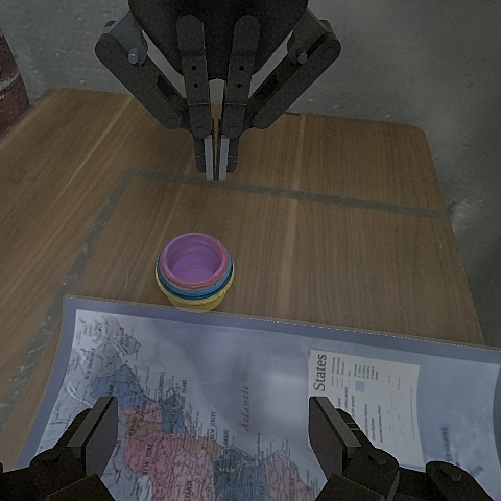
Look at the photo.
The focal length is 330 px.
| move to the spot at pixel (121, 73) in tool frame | Left 48 mm, then up 166 mm, then forward 31 mm. |
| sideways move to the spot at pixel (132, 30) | Left 41 mm. |
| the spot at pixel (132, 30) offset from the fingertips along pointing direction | 22 mm. |
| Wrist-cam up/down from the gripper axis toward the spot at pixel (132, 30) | Up. |
